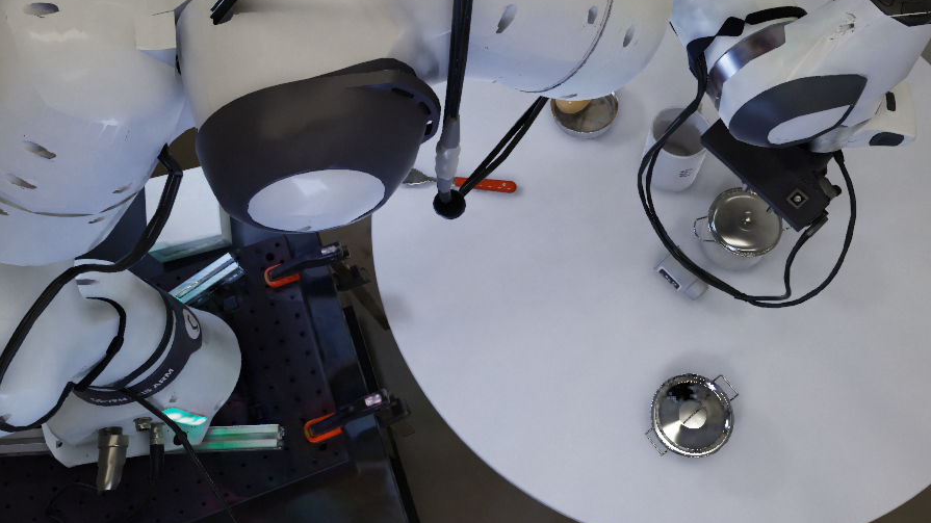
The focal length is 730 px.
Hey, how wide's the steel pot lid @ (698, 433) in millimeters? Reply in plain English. 101 millimeters, roughly.
